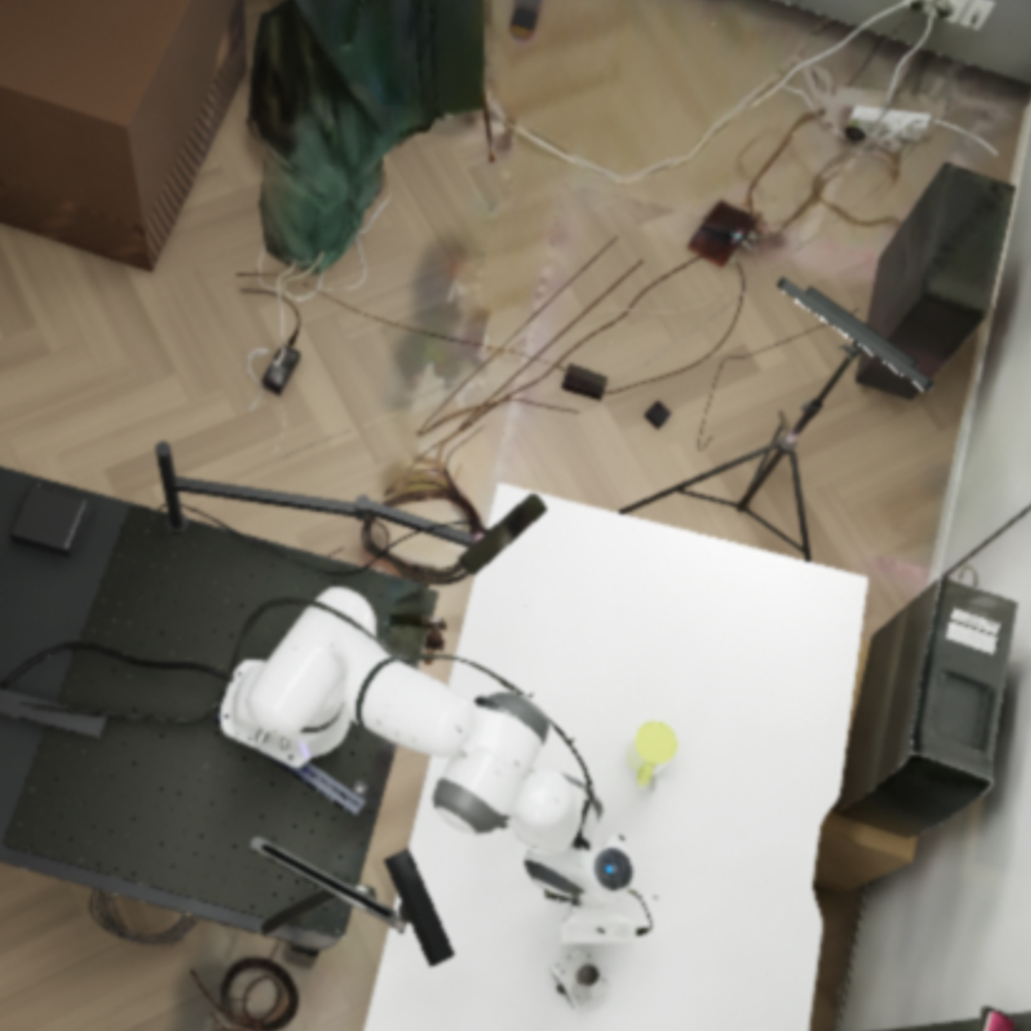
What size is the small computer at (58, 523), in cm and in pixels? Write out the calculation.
True size ≈ 12.3 cm
Edge pixels: (17, 511), (82, 530)
Apparent size = √((82 - 17)² + (530 - 511)²) = 68 px
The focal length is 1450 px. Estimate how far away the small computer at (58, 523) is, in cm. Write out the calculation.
Distance = focal length · true size / apparent size = 1450 · 12.3 / 68 = 262.3 cm
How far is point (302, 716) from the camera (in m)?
2.174
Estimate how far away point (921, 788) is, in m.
2.850
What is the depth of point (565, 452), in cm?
386.8
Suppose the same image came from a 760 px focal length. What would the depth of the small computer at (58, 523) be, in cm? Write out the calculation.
Distance = focal length · true size / apparent size = 760 · 12.3 / 68 = 137.5 cm
